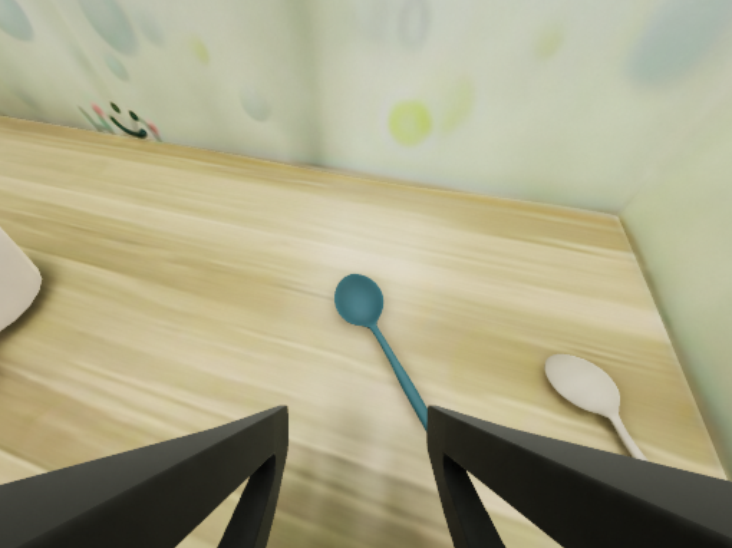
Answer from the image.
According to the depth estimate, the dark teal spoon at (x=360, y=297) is 23.2 cm from the camera.
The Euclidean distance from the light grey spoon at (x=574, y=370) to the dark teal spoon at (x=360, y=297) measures 16.0 cm.
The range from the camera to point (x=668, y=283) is 24.2 cm.
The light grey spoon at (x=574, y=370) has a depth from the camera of 19.7 cm.
